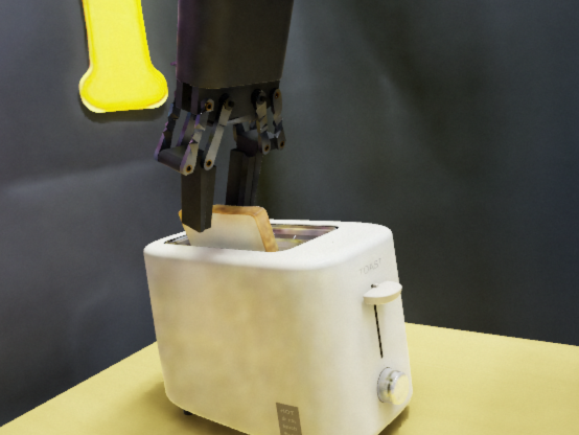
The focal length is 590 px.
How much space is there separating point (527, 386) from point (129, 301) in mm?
559

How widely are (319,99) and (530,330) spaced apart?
0.589 m

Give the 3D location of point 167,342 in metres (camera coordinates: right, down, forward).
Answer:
(-0.113, 0.116, 0.547)

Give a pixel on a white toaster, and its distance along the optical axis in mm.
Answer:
(346, 376), 445 mm

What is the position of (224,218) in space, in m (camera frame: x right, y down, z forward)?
(-0.055, 0.000, 0.492)

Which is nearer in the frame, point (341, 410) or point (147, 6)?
point (341, 410)

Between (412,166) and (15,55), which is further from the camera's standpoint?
(412,166)

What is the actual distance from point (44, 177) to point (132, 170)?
14.6 cm

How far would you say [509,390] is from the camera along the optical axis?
53.4 centimetres

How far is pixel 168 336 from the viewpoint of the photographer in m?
0.543

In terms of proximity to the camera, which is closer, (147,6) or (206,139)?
(147,6)

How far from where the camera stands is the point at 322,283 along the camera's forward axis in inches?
16.92

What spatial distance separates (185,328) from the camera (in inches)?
20.57

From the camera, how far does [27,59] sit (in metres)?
0.708

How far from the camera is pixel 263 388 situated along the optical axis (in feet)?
1.548

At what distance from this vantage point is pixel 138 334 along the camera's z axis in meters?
0.888

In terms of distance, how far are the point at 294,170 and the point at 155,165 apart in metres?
0.372

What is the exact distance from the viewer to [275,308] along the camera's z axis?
1.464 feet
